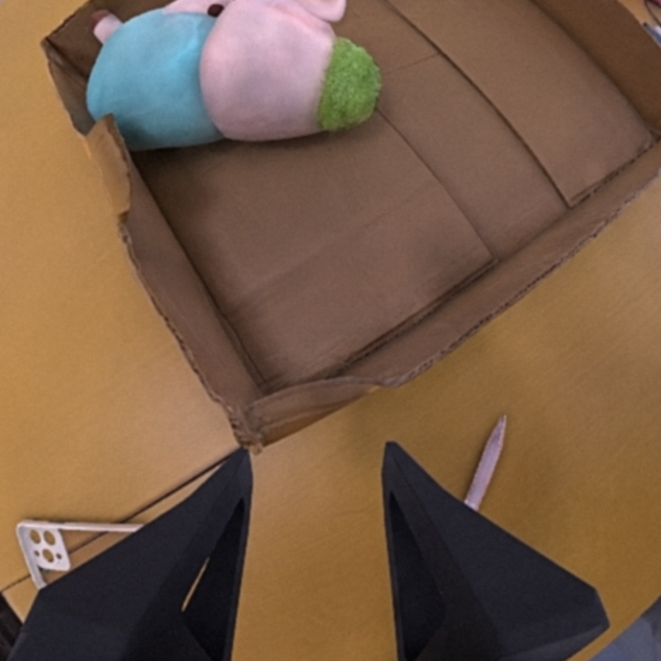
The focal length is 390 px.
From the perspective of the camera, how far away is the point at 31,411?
24.2cm

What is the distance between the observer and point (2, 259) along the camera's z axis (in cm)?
25.1

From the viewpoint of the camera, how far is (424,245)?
0.24 metres

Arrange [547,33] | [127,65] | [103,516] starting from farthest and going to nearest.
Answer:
1. [547,33]
2. [103,516]
3. [127,65]

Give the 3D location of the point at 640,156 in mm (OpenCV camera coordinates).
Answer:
(298, -169, 260)

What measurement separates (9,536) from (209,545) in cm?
35.1

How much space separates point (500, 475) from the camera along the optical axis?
24.3 centimetres

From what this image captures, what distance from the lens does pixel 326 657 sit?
0.23 m

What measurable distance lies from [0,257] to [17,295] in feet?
0.16

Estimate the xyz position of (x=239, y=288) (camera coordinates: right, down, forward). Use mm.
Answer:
(-58, -27, 243)

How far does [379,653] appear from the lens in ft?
0.76

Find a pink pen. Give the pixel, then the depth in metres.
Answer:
(492, 442), 0.235 metres

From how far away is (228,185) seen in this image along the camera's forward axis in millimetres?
248

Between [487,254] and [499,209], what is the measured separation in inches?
1.57

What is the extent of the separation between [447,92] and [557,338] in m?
0.21

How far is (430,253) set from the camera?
24.4 cm

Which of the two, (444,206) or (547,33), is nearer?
(444,206)

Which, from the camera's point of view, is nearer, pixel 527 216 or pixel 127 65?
pixel 127 65
